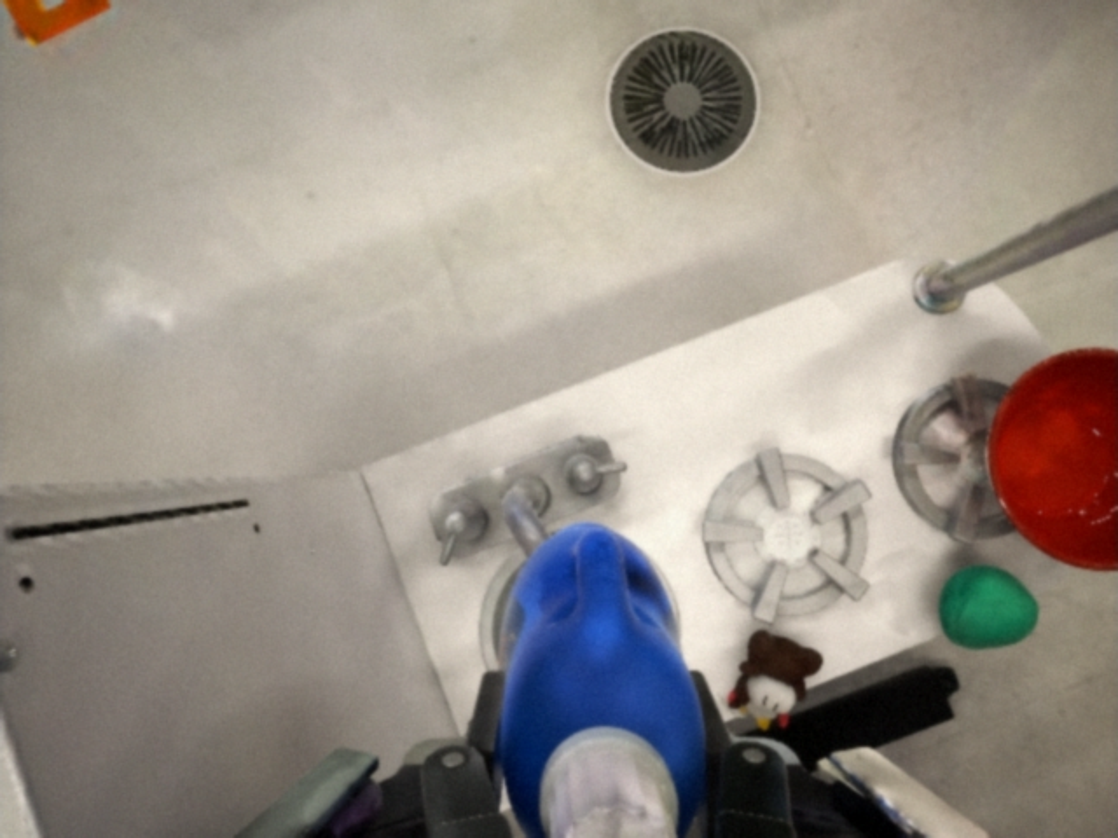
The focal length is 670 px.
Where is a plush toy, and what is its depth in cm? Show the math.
Position in the image: (760, 681)
Opposite edges: (751, 715), (791, 639)
Size in the image = √((791 - 751)² + (715 - 639)²) = 86 px
Physical size ≈ 6.7 cm
Distance from the camera = focal length · physical size / size in the image = 670 · 6.7 / 86 = 52.2 cm
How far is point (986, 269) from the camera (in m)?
0.484
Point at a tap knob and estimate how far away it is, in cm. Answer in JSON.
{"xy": [463, 515], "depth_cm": 48.9}
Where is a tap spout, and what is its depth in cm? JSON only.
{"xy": [524, 514], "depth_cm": 40.1}
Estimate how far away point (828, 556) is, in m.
0.525
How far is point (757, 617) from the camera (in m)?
0.522
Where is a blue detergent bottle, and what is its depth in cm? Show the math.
Position in the image: (591, 639)
Opposite edges: (505, 682), (691, 678)
Size in the image = √((691 - 505)² + (682 - 678)²) = 186 px
Physical size ≈ 3.9 cm
Distance from the camera = focal length · physical size / size in the image = 670 · 3.9 / 186 = 14.0 cm
